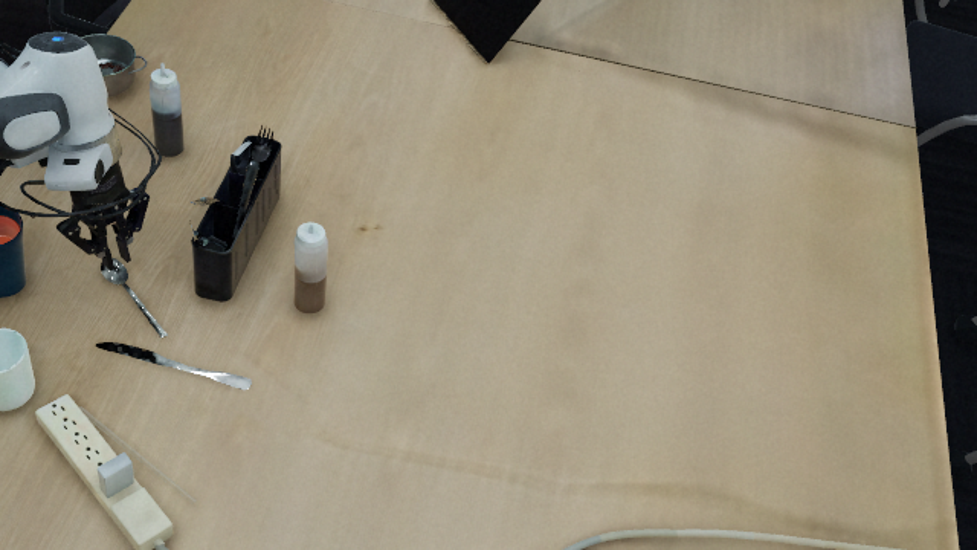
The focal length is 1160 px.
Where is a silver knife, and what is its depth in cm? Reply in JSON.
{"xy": [219, 375], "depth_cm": 164.1}
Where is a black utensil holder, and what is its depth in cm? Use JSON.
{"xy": [228, 277], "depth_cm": 169.9}
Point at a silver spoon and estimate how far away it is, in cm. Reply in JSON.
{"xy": [116, 278], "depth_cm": 174.0}
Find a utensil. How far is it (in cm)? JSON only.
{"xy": [251, 170], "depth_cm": 170.1}
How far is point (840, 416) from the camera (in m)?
1.734
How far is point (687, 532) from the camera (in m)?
1.523
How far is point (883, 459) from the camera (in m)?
1.689
